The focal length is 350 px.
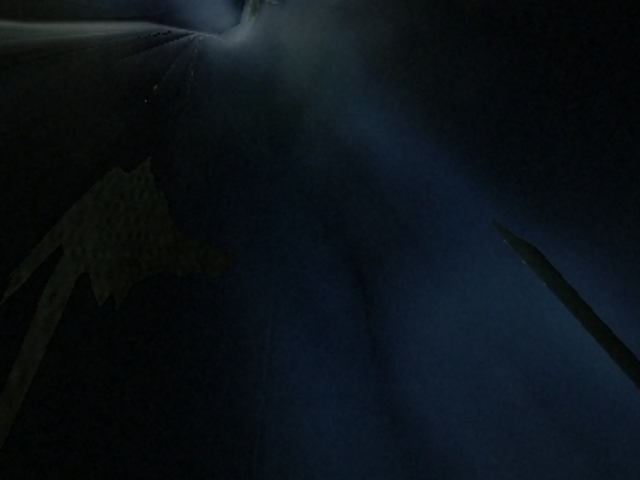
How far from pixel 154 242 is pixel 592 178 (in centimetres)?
9.2

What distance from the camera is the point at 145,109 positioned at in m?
0.131

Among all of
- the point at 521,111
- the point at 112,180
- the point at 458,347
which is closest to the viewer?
the point at 521,111

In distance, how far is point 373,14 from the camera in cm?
8.0

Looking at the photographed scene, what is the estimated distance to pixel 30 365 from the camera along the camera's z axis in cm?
6.5

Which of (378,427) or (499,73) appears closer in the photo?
(499,73)

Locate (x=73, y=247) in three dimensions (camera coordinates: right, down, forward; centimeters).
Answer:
(-6.4, 0.1, 8.4)

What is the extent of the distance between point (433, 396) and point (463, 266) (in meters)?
0.026

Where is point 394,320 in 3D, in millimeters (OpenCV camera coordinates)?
(16, 18, 84)

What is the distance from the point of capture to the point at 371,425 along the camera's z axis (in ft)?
0.239

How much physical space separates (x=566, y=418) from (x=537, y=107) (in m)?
0.045

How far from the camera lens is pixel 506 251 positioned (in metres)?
0.064

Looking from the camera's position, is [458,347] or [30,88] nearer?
[458,347]

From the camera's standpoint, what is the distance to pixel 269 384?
0.072 meters

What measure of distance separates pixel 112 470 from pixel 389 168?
0.082 meters

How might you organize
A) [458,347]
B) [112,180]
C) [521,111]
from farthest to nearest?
[112,180] > [458,347] > [521,111]

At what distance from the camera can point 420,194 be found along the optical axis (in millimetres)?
80

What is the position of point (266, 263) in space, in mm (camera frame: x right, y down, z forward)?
(-16, 6, 96)

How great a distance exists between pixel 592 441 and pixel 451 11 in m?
0.067

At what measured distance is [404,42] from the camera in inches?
2.71

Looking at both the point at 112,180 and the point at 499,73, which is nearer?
the point at 499,73

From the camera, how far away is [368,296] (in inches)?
3.62

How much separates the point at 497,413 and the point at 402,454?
0.065 ft
